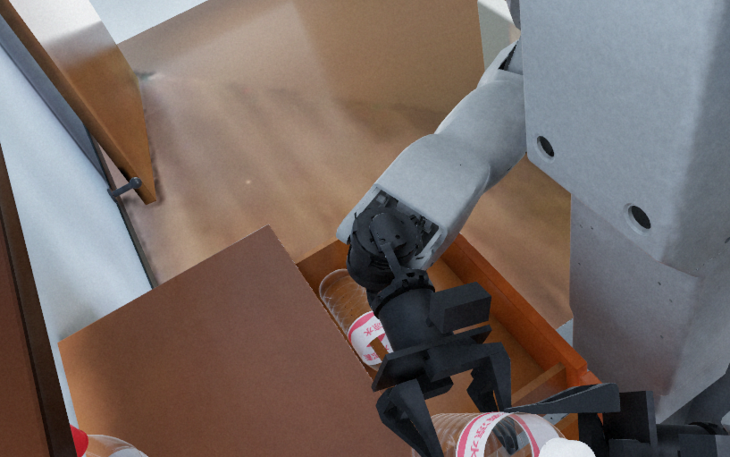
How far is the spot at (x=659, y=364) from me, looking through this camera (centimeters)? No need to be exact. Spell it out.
Seventy-six centimetres
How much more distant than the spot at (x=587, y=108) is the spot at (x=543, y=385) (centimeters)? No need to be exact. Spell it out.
Twenty-seven centimetres
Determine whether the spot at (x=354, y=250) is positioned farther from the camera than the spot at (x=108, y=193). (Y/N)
N
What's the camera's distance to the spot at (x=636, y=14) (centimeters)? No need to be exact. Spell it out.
Forty-one centimetres
